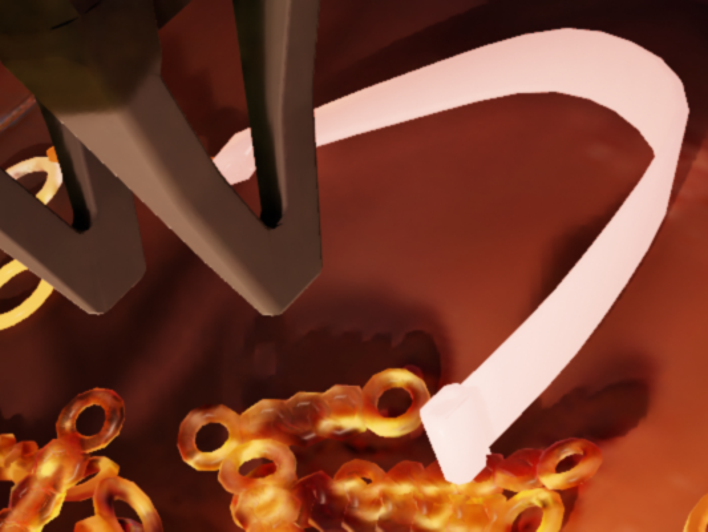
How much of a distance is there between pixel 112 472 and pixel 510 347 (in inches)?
5.34

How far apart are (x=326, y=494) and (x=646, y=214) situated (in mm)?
101

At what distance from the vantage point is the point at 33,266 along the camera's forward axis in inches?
22.21

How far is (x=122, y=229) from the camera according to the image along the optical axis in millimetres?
576

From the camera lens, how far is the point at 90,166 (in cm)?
57.1

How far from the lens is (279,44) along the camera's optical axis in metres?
0.530

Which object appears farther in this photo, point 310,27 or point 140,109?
point 310,27

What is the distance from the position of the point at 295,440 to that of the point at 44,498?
84mm

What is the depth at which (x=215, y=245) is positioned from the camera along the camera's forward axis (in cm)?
52.6

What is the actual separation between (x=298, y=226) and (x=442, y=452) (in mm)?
183

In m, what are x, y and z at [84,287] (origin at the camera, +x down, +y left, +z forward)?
(0.004, 0.048, 0.569)

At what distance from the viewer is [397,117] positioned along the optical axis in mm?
847

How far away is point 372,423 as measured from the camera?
765mm

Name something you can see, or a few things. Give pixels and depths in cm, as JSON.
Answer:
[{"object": "pink strap", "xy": [416, 95], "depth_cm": 84.9}, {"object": "gold chain", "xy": [261, 502], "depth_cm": 75.1}]

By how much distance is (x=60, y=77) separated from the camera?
0.493m

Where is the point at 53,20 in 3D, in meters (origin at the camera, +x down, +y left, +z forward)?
(-0.037, 0.045, 0.483)

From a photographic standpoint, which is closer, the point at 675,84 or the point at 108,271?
the point at 108,271
